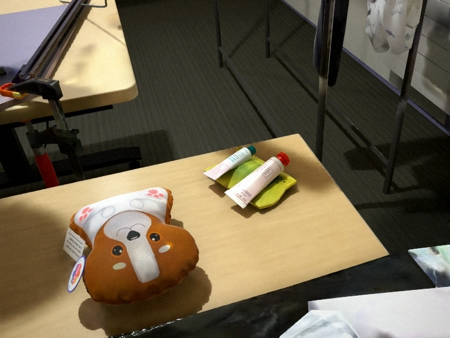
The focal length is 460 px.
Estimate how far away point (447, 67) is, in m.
1.70
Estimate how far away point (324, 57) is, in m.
1.21
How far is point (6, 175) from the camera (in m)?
1.74
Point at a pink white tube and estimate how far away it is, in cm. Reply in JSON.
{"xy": [221, 167], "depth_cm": 52.3}
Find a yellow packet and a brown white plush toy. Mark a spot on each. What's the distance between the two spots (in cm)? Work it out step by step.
Yellow packet: at (266, 200), depth ≈ 49.3 cm
Brown white plush toy: at (120, 241), depth ≈ 38.9 cm
Offset in the image plane ≈ 13.7 cm
Depth offset = 49.3 - 38.9 = 10.4 cm
Straight-line distance = √(offset in the image plane² + depth offset²) = √(13.7² + 10.4²) = 17.2 cm
